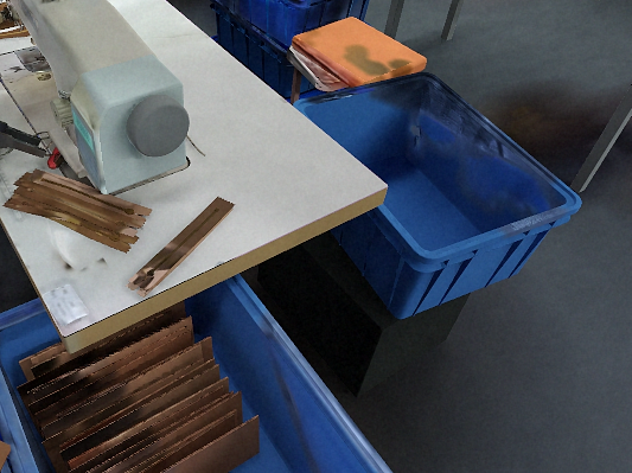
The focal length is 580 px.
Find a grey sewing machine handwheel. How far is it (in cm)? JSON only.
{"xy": [154, 122], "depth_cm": 68.9}
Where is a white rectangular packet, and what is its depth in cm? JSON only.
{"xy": [70, 305], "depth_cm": 71.2}
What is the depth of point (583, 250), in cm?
190.7
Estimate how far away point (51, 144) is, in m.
0.930
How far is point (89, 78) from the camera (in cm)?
70.9
